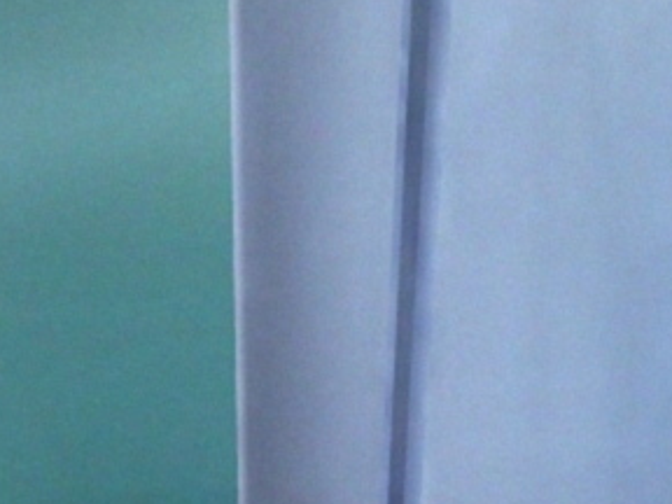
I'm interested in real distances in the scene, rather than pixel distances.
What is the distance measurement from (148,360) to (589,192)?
0.22 meters

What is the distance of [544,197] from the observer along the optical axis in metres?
0.06

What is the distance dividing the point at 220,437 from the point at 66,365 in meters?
0.04

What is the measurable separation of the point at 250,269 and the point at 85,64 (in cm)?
32.0

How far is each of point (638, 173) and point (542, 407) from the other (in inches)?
0.50

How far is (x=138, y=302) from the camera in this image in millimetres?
287

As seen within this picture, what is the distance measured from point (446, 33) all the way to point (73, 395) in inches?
8.61

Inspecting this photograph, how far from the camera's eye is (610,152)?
2.41 inches

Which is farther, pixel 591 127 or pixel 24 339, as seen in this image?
pixel 24 339

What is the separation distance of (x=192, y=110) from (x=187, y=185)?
0.03 metres

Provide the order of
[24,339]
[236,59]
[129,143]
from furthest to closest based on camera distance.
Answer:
[129,143] > [24,339] > [236,59]

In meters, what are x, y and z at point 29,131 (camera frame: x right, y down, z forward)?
(-0.077, -0.030, 0.348)

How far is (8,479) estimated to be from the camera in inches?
9.87

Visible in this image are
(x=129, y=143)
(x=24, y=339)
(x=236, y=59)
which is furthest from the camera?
(x=129, y=143)

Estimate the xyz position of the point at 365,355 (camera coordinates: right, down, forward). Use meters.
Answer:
(0.001, 0.005, 0.065)

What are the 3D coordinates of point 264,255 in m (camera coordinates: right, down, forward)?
(-0.003, 0.000, 0.062)

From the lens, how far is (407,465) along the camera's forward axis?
0.07 metres

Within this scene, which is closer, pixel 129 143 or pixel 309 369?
pixel 309 369

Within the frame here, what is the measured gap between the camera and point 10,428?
262 mm

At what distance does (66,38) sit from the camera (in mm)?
386

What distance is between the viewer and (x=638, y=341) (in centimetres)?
6.6

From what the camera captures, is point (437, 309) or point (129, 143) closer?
point (437, 309)

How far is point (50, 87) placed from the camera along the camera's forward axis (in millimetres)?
365
